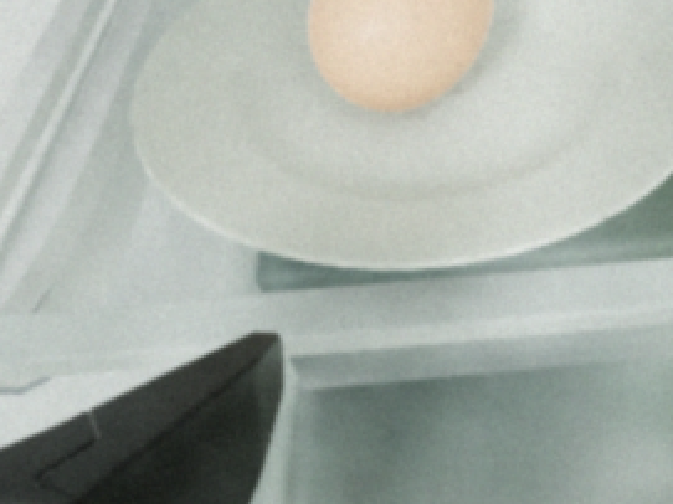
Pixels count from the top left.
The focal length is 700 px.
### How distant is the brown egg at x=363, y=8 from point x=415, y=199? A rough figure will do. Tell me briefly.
About 4 cm.

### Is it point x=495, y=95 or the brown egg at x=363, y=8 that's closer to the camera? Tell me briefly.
I'd say the brown egg at x=363, y=8.

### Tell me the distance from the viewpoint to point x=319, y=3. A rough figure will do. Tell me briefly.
The camera is 17 cm from point x=319, y=3.

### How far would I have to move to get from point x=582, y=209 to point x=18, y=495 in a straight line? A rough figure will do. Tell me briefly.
Somewhere around 12 cm.

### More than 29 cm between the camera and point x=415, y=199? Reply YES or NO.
NO.

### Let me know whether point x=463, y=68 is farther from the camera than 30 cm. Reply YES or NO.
NO.

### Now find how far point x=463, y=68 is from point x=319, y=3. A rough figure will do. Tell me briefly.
About 4 cm.

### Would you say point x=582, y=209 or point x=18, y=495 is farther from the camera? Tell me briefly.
Point x=582, y=209 is farther.

